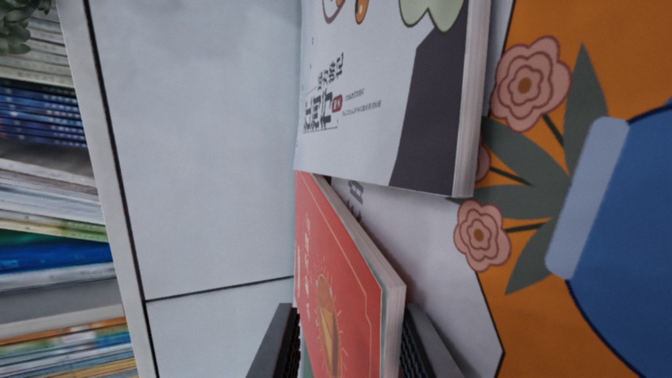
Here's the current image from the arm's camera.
From the camera's viewpoint, the farther of the red book at x=339, y=285 and point x=424, y=188 is the red book at x=339, y=285.
The camera sees the shelved book at x=14, y=121 at a depth of 12.0 inches.
The z-distance from the camera to point x=84, y=347 is 15.9 inches.
Depth-wise, of point x=596, y=287 and point x=326, y=45, the nearer is point x=596, y=287.
The estimated distance from the shelved book at x=14, y=121 to point x=424, y=188 is 15.8 inches.
The camera is separated from point x=604, y=64 by 2.2 inches.
The straight-line distance between the red book at x=339, y=285 and point x=528, y=229 is 4.1 inches.
Looking at point x=368, y=278 and point x=528, y=229, what sits nearer the lens is point x=528, y=229.
